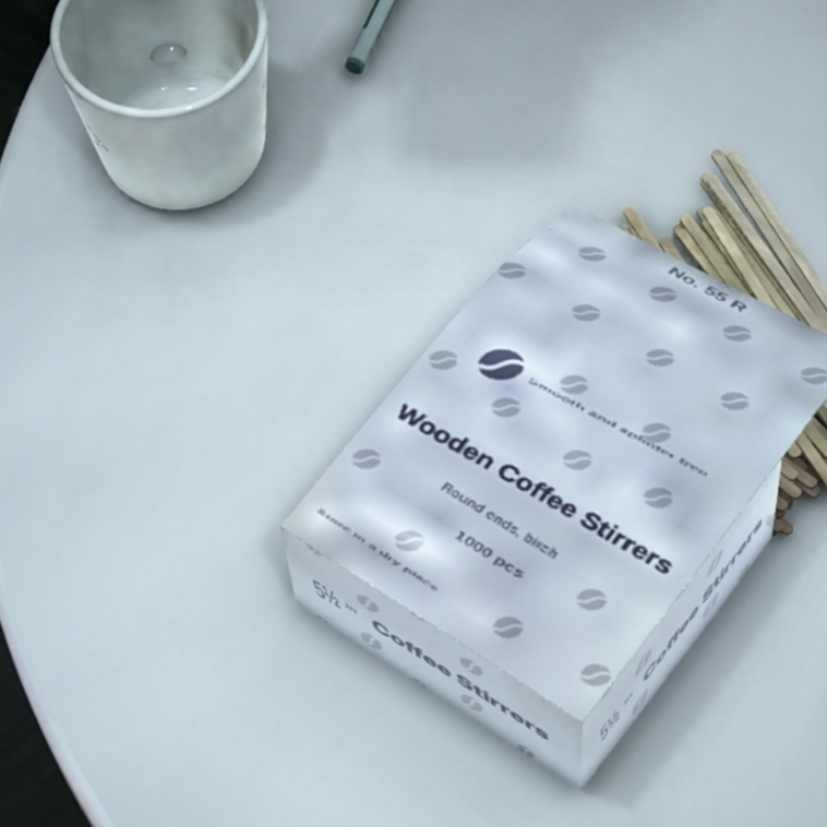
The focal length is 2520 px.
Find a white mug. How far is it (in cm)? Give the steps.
Pixel: (124, 34)
Endpoints: (63, 81), (266, 81)
Span in pixels = 266 - 63 = 203 px
Physical span ≈ 8.8 cm
Depth = focal length * physical span / span in pixels = 2520 * 8.8 / 203 = 109.2 cm
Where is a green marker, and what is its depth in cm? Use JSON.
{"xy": [359, 51], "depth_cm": 118.1}
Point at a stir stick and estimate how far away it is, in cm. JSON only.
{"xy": [739, 170], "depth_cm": 114.4}
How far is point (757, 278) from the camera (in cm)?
111.0
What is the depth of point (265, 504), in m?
1.073
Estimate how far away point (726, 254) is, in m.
1.113
